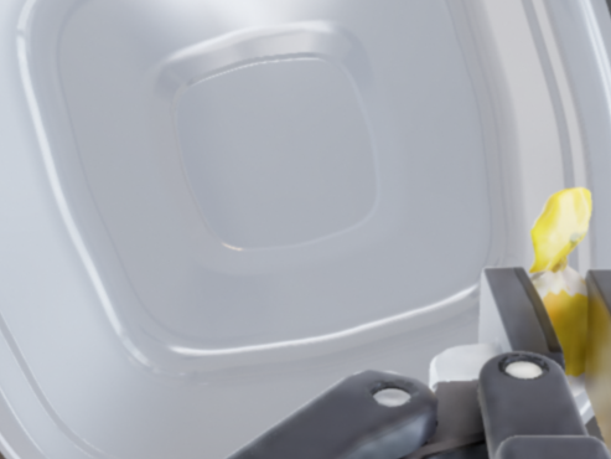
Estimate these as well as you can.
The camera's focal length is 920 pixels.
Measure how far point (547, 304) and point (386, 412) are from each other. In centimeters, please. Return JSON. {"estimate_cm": 5.6}
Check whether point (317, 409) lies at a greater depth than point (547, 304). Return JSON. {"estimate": false}
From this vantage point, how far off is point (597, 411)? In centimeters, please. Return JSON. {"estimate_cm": 14.9}
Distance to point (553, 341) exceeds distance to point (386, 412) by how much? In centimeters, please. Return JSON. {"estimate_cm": 2.1}
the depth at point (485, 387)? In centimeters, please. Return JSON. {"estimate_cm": 11.5}
